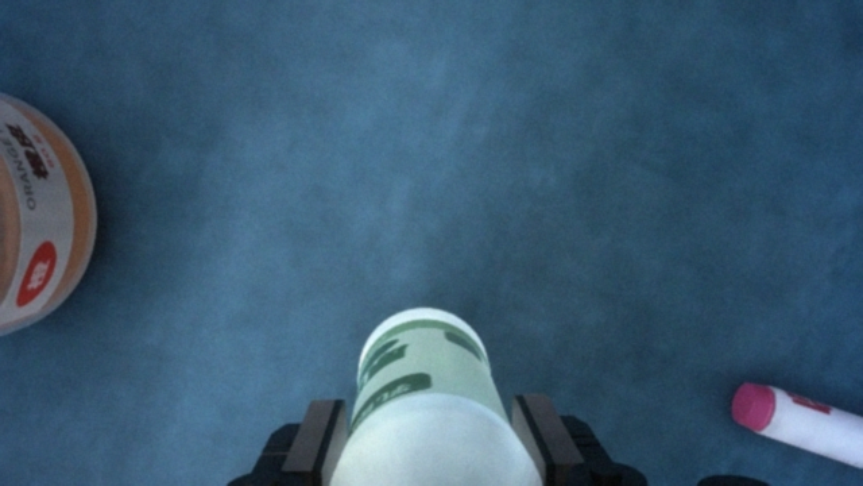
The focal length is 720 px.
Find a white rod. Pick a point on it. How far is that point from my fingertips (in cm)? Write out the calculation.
Where the fingertips would meet: at (431, 451), depth ≈ 15.0 cm
White rod: at (758, 400), depth ≈ 22.9 cm
Forward = object depth - fingertip depth = 22.9 - 15.0 = 7.9 cm
Right of the fingertips ≈ 10.4 cm
Down from the fingertips ≈ 0.7 cm
Distance = sqrt(forward^2 + right^2 + down^2) = sqrt(7.9^2 + 10.4^2 + 0.7^2) = 13.1 cm
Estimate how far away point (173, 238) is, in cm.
23.9
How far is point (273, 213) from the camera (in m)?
0.238
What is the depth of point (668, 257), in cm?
23.9
